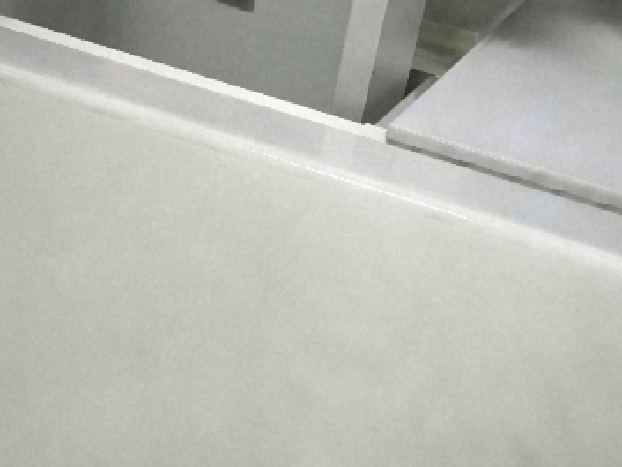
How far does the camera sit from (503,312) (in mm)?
239

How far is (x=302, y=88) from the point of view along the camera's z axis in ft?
1.453

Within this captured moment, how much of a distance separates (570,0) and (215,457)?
0.464 meters

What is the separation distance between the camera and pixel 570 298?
0.759 ft

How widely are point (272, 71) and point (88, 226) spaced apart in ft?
0.631

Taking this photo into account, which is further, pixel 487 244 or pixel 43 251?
pixel 43 251

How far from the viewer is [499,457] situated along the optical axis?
0.255m

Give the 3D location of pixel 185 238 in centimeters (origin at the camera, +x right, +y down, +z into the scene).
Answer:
(-3.5, 0.1, 26.5)

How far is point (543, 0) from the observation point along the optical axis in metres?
0.604

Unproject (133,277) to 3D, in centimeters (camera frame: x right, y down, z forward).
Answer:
(-5.2, 1.3, 27.6)

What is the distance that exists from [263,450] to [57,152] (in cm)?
10.7

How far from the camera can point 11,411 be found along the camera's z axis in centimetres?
31.1

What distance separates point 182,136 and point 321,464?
10.5 cm

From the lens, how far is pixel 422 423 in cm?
26.0

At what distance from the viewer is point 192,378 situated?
282 mm

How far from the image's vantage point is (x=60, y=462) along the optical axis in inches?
12.29

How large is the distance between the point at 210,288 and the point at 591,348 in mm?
108

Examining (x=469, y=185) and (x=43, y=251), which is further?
(x=43, y=251)

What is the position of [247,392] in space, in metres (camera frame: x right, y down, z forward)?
(-0.019, 0.047, 0.277)

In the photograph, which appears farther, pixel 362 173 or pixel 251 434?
pixel 251 434

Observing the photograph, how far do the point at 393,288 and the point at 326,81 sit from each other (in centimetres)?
20.9
